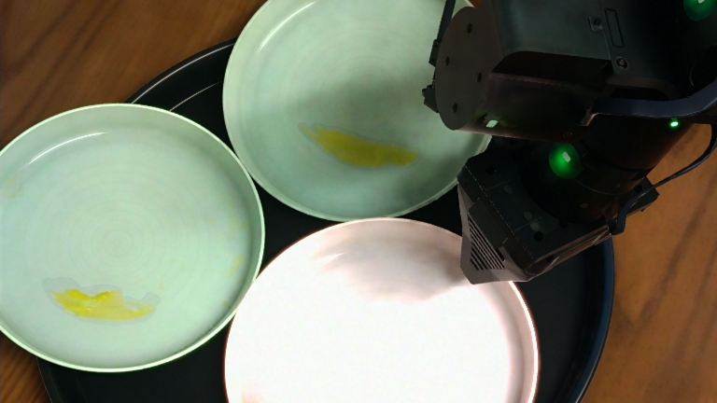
Input: Next: depth of the pale mint-green plate @ (163, 235) minus depth of point (607, 50).
Output: 25.2 centimetres
Input: Let me know the depth of point (631, 167).
Output: 58.9 centimetres
Input: Estimate the distance that separates point (610, 206) and point (631, 167).
Output: 3.8 centimetres
